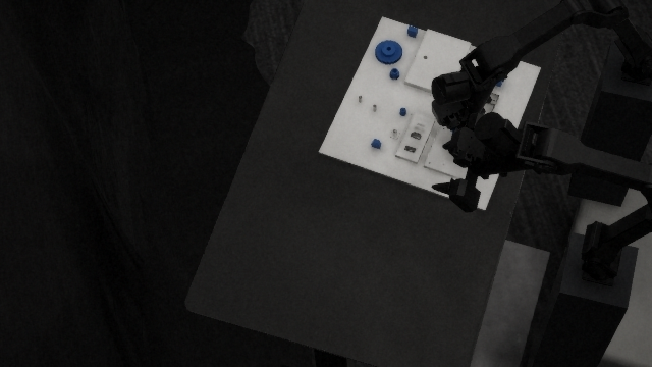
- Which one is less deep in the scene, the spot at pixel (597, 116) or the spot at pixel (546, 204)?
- the spot at pixel (597, 116)
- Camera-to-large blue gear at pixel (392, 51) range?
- 2.71 m
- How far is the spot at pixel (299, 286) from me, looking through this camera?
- 2.49 m
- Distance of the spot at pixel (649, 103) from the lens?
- 2.67 m
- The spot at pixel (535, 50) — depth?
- 2.73 m
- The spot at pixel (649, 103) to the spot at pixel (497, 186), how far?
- 0.41 m
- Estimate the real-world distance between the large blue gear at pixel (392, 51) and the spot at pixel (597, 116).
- 0.50 m
